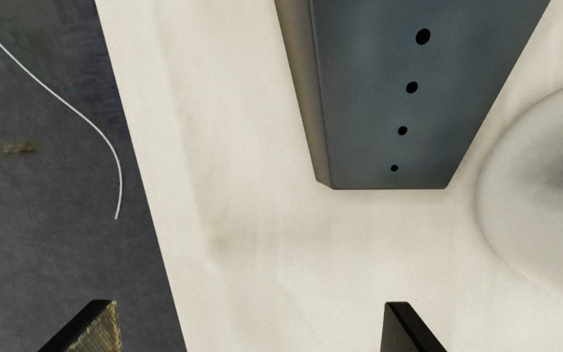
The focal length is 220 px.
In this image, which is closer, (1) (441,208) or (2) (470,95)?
(2) (470,95)

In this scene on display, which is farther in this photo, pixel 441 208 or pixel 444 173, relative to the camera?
pixel 441 208

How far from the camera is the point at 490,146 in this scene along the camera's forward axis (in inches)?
4.33

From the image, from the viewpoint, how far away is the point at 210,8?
88 millimetres

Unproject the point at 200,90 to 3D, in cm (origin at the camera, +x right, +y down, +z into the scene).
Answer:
(-3.7, -3.9, 9.6)

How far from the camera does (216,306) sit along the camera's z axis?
0.409ft

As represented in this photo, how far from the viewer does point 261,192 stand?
0.359 ft

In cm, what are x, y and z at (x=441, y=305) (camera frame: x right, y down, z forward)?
(8.7, 7.0, 13.2)

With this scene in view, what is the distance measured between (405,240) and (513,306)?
0.248ft

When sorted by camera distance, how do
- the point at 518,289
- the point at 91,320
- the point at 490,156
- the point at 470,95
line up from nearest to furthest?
the point at 91,320
the point at 470,95
the point at 490,156
the point at 518,289

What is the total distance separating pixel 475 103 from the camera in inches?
3.30

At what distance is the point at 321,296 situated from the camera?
0.415 ft

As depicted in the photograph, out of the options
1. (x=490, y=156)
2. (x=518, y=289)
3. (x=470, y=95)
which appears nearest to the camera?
(x=470, y=95)

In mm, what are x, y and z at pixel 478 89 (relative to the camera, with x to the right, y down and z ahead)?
(70, -31, 82)

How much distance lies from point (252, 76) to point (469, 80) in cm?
8.1

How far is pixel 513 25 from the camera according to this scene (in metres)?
0.074

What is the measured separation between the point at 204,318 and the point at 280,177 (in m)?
0.091

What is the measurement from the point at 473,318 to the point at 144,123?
0.202 meters

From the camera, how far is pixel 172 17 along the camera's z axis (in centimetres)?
8.7

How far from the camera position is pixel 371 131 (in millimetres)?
86

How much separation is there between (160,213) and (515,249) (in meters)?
0.163

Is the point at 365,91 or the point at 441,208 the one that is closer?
the point at 365,91
